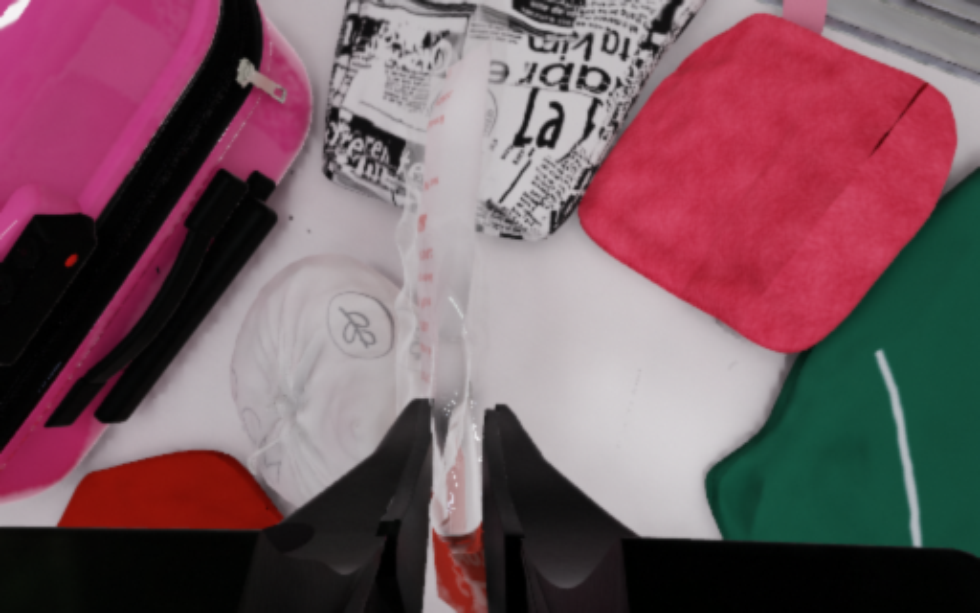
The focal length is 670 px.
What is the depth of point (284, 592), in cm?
4.0
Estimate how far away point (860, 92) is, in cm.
37.3
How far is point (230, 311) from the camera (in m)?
0.489
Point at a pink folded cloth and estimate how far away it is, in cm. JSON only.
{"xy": [781, 115], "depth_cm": 39.4}
